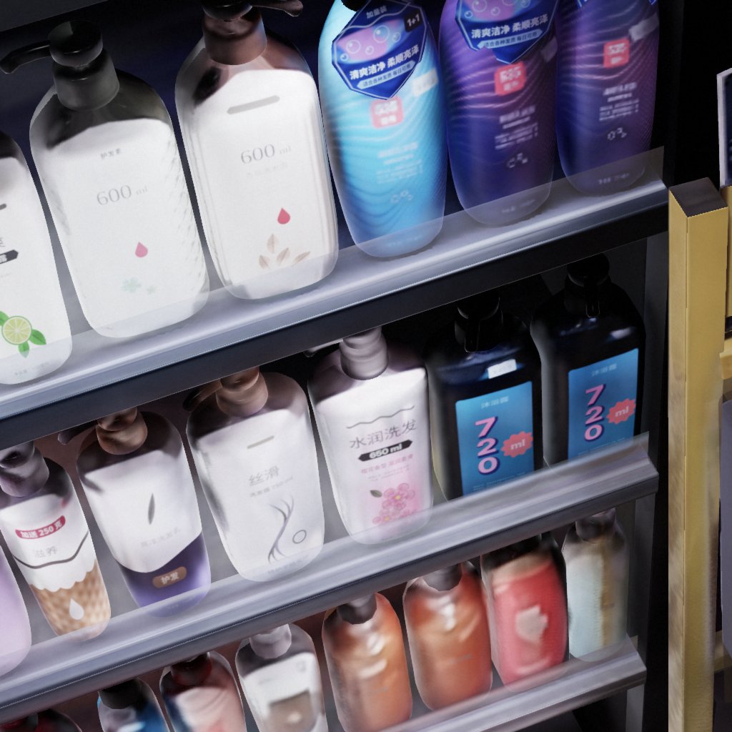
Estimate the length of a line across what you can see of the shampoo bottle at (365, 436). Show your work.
Physical size ≈ 8.0 cm
Opposite edges: (322, 447), (430, 420)
Size in pixels = sqrt((430 - 322)^2 + (447 - 420)^2) = 111 px
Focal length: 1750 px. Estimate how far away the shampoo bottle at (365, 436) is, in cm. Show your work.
Depth = focal length * physical size / size in pixels = 1750 * 8.0 / 111 = 126.1 cm
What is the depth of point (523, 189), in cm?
111.5
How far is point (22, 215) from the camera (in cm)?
99.0
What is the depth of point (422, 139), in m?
1.05
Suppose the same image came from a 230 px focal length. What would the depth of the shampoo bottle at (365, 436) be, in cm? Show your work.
Depth = focal length * physical size / size in pixels = 230 * 8.0 / 111 = 16.6 cm
